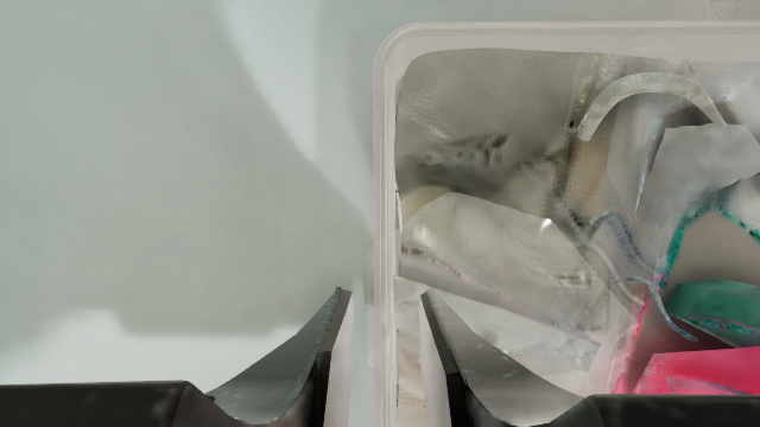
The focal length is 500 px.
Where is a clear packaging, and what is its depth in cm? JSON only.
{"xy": [540, 113], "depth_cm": 14.7}
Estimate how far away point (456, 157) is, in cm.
15.1
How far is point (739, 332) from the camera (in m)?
0.149
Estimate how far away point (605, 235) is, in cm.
15.2
